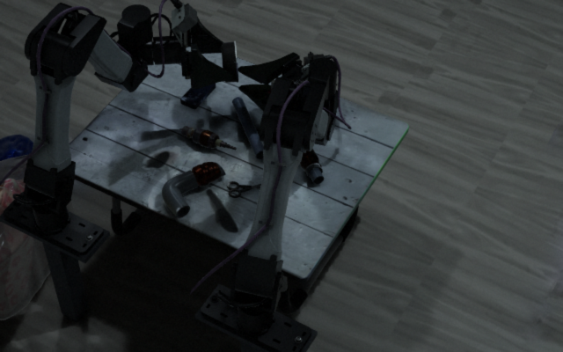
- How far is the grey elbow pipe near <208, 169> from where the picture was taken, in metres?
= 2.06
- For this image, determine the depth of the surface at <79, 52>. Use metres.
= 1.78
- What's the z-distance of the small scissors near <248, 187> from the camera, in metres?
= 2.07
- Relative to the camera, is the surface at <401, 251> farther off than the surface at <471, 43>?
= No.
